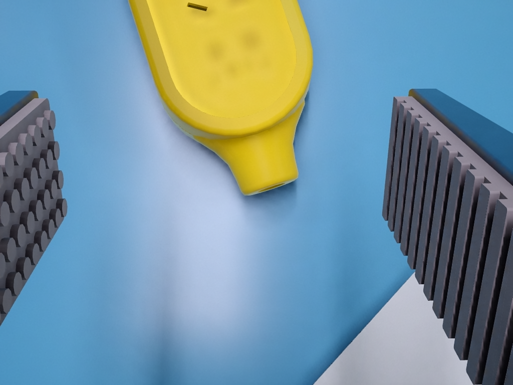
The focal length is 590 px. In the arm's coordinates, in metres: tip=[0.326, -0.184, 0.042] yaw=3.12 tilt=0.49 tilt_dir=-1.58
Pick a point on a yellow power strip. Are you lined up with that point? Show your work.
Yellow power strip: pixel (229, 66)
Where the gripper would land: (233, 202)
Error right in the picture ≈ 0.000 m
Error up in the picture ≈ 0.045 m
Picture right, in the arm's axes = (cos(yaw), sin(yaw)) = (cos(3.12), sin(3.12)) = (-1.000, 0.022)
Picture up, in the arm's axes = (-sin(yaw), cos(yaw)) = (-0.022, -1.000)
Move = error right * picture right + error up * picture up = 0.000 * (-1.000, 0.022) + 0.045 * (-0.022, -1.000) = (-0.001, -0.045) m
Target = tip + move = (0.326, -0.184) + (-0.001, -0.045) = (0.325, -0.229) m
Distance to move = sqrt((-0.001)^2 + (-0.045)^2) = 0.045 m
Lined up (within 0.02 m)? 0.045 >= 0.02, so no
